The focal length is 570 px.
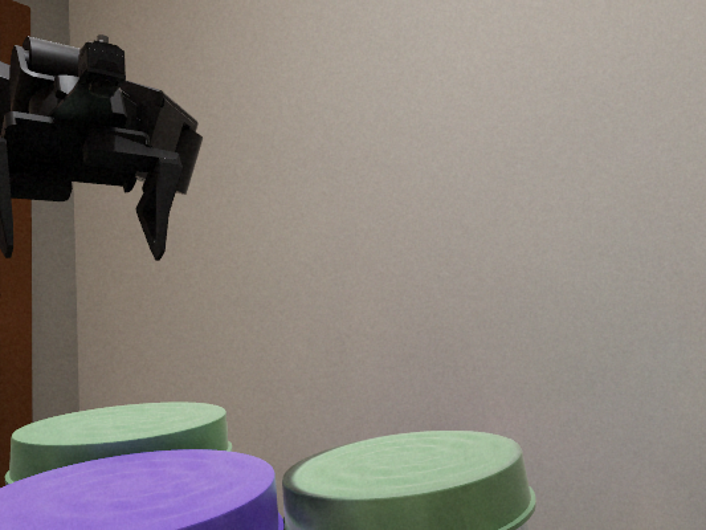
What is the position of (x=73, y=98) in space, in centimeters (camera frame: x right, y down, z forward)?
(-20.5, -12.2, 42.8)

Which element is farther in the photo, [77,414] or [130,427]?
[77,414]

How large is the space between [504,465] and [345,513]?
0.056 meters

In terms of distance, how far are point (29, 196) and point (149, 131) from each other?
9.52 inches

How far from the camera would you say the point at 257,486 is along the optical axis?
181mm

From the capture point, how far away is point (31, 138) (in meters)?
0.440

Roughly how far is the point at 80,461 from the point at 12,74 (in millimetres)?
389

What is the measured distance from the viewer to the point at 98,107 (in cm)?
44.3

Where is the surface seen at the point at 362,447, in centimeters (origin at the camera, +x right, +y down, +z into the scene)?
(0.4, 8.0, 25.1)

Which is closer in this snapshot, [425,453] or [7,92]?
[425,453]

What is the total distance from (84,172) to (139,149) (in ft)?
0.195

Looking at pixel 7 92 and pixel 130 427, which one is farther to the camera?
pixel 7 92

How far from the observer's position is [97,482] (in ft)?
0.635

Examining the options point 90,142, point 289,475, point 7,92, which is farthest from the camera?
point 7,92

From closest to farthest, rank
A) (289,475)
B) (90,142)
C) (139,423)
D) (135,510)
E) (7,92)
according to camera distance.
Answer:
1. (135,510)
2. (289,475)
3. (139,423)
4. (90,142)
5. (7,92)

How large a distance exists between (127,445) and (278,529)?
0.265ft

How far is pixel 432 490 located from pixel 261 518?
0.174 feet

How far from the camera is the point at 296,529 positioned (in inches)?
7.77

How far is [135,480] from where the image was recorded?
19.5 cm

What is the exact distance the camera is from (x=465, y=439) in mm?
241

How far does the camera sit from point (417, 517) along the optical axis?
0.576 ft

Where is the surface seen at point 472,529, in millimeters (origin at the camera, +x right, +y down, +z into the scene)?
(38, 83, 178)

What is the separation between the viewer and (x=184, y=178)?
0.796m
